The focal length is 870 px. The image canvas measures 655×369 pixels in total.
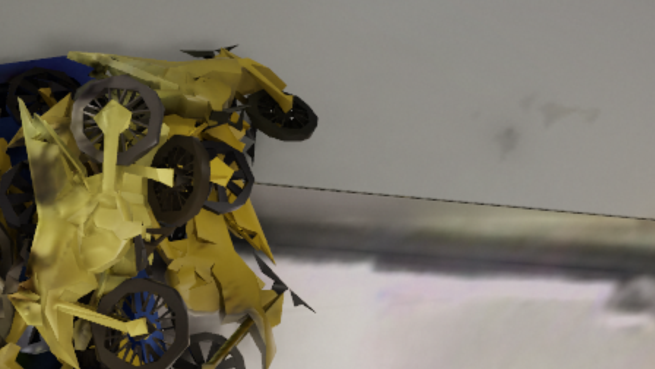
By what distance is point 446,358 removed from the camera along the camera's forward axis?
49.1 centimetres

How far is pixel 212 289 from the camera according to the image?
1.352 ft

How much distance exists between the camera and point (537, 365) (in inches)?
19.77

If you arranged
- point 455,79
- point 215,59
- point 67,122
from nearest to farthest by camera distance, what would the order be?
point 67,122 → point 215,59 → point 455,79

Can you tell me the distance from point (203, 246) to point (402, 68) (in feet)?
0.658

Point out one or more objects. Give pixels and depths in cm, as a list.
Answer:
- motorcycle (228,289): 40.9 cm

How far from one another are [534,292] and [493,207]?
0.182 feet

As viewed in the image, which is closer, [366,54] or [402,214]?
[402,214]

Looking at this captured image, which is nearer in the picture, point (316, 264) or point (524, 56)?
point (316, 264)

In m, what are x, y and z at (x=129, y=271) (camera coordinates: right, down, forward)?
(-0.085, 0.037, 0.375)

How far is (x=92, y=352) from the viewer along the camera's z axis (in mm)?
381

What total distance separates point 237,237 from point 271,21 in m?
0.144

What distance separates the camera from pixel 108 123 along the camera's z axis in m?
0.347

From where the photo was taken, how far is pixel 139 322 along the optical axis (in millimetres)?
327

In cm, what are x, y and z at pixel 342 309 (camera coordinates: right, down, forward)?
(0.8, 6.9, 48.6)

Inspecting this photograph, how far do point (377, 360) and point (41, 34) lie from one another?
0.877 feet

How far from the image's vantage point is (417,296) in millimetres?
500

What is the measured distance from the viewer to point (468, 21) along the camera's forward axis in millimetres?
580
